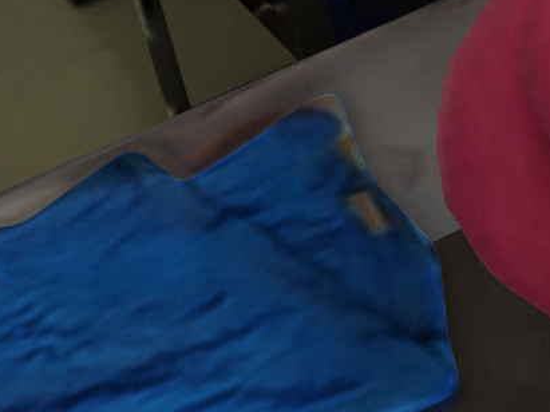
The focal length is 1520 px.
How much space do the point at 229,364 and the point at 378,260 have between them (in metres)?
0.041

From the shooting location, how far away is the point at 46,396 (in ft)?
1.035

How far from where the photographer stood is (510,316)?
1.025 ft

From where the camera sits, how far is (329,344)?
0.311 m

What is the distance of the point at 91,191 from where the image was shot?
367 millimetres

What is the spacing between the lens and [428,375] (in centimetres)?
29.9

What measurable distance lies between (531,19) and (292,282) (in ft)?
0.450

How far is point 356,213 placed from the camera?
0.342m

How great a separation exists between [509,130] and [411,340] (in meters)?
0.102

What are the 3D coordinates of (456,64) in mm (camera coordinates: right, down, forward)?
(27, -21, 224)

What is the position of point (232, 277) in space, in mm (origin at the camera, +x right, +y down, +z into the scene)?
(-9, 16, 333)

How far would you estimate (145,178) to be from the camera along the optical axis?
0.367 meters

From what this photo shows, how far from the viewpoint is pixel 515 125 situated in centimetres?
21.1

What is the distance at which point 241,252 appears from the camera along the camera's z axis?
13.34 inches

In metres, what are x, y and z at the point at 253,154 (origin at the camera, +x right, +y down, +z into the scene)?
(-0.005, -0.012, 0.365)
